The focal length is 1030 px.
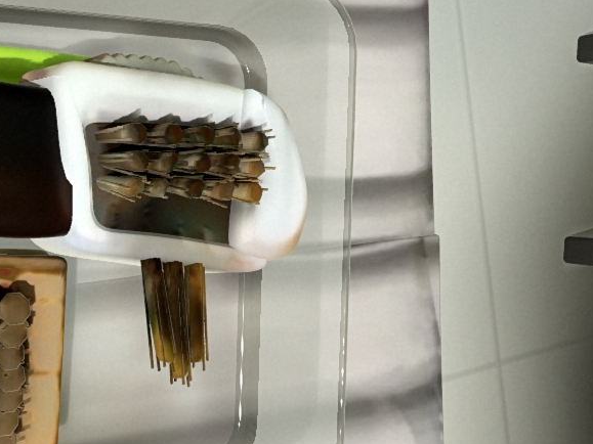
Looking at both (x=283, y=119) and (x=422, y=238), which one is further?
(x=422, y=238)

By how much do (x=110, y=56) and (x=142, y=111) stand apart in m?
0.014

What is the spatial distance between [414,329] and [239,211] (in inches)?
3.81

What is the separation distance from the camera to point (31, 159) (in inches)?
7.04

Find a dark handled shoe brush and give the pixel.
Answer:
(142, 188)

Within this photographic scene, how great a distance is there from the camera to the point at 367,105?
27.6cm

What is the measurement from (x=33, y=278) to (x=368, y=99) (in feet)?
0.359

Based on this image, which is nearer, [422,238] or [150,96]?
[150,96]

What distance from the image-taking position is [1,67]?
0.710 ft

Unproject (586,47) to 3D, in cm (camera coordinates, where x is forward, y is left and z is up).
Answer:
(129.2, -35.4, 21.4)

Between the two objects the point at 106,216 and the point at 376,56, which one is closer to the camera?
the point at 106,216

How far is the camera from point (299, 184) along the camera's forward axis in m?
0.213

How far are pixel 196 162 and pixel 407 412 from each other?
0.413 feet

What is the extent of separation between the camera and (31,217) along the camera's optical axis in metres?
0.177

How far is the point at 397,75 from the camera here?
0.280m

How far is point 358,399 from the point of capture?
27.8cm

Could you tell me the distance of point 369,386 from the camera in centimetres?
27.9

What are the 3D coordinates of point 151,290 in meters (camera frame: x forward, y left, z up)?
(0.194, 0.028, -0.013)
